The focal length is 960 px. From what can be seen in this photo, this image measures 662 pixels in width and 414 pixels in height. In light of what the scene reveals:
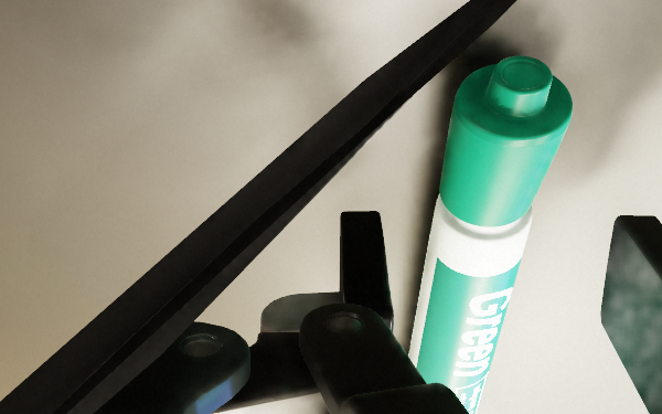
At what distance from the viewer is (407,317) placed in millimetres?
219

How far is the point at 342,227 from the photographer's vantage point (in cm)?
15.9

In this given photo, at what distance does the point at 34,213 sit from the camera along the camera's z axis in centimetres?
19.0

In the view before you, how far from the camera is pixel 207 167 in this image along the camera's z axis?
0.591ft

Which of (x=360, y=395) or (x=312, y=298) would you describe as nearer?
(x=360, y=395)

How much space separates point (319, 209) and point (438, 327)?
33 mm

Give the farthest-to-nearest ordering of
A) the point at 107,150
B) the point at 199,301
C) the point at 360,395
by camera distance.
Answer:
the point at 107,150, the point at 360,395, the point at 199,301

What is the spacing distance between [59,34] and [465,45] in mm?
109

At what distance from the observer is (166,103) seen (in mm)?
168

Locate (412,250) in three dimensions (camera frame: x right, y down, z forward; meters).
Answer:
(0.017, 0.009, 0.200)

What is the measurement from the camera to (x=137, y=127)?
0.565 feet

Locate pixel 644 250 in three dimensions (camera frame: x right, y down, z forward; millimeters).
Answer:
(49, 7, 153)

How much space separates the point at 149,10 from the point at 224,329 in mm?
57

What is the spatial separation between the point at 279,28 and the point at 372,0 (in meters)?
0.015

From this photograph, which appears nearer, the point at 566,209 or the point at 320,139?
the point at 320,139

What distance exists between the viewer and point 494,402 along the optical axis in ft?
0.819

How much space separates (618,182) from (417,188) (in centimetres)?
3.8

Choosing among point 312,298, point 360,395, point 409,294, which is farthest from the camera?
point 409,294

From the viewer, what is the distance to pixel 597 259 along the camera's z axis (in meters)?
0.203

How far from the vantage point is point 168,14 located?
0.503 ft

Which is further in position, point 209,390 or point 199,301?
point 209,390

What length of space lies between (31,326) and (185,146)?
74mm

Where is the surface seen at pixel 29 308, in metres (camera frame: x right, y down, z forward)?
(-0.068, 0.023, 0.215)
